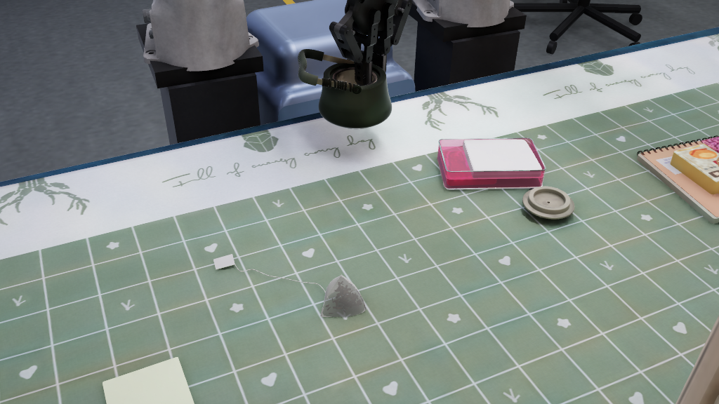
| camera range to the dark green kettle @ x=342, y=98 | 85 centimetres. |
| nearer the camera, the grey tea bag @ x=342, y=299 or the pink spiral notebook @ x=662, y=156 | The grey tea bag. |
| Distance (the round kettle lid @ x=548, y=205, the yellow food box @ x=694, y=163) | 20 centimetres. |
